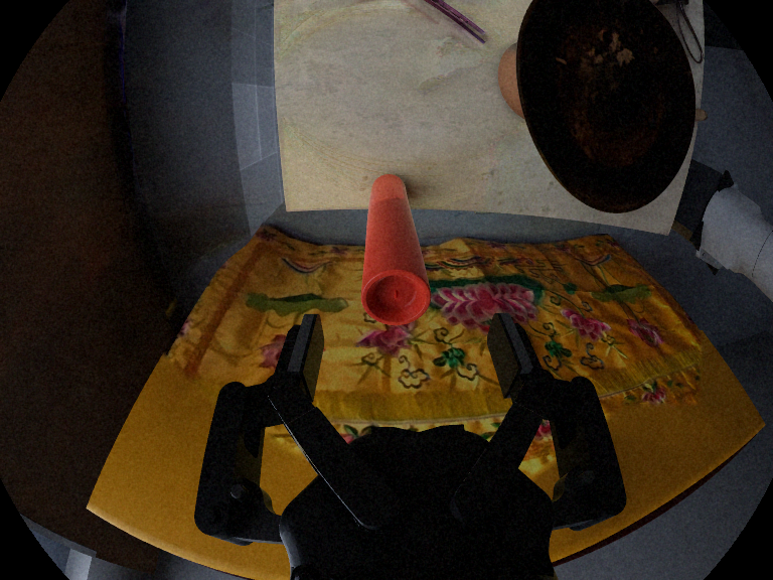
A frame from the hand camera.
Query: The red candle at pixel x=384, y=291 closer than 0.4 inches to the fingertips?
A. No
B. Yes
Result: A
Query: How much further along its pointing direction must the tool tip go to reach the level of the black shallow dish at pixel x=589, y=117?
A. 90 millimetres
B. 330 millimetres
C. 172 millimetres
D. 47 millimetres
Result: A
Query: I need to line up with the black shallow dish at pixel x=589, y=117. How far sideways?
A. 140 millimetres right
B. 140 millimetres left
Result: A
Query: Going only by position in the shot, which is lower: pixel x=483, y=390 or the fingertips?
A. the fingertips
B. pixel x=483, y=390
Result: B
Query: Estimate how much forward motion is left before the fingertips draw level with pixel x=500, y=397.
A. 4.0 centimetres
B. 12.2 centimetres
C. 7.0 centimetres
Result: B
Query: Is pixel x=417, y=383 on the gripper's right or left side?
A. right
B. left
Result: A
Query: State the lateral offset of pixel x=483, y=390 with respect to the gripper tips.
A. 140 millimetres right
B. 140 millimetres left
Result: A
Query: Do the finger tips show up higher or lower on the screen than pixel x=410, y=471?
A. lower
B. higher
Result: B
